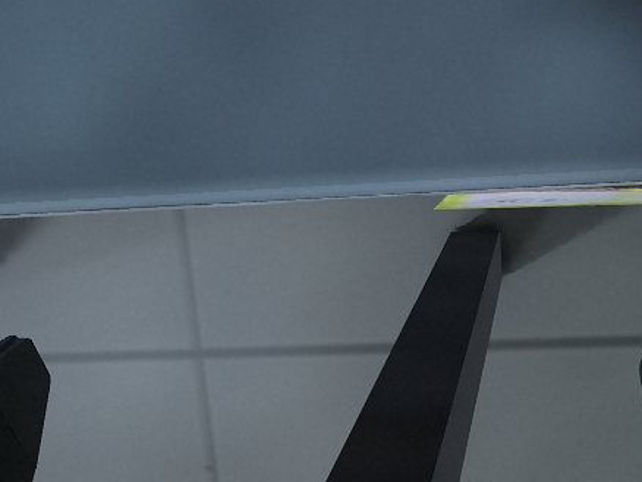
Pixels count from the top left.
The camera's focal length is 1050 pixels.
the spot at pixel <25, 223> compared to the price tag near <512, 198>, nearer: The price tag near <512, 198>
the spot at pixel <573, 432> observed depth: 113 cm
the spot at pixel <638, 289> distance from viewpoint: 108 cm
